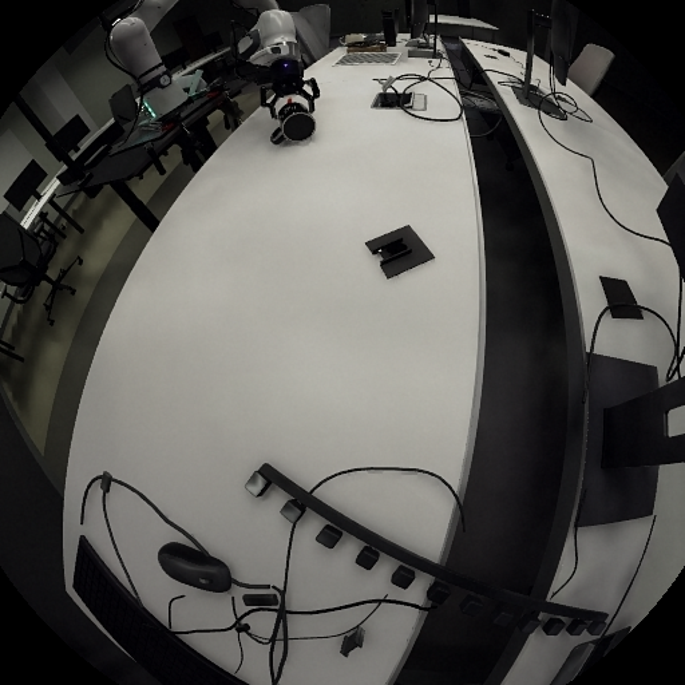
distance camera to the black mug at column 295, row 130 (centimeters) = 52
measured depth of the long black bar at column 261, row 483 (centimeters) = 28
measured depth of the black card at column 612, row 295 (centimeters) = 30
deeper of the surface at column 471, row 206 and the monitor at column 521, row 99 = monitor at column 521, row 99
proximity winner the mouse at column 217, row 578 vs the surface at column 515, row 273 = mouse at column 217, row 578
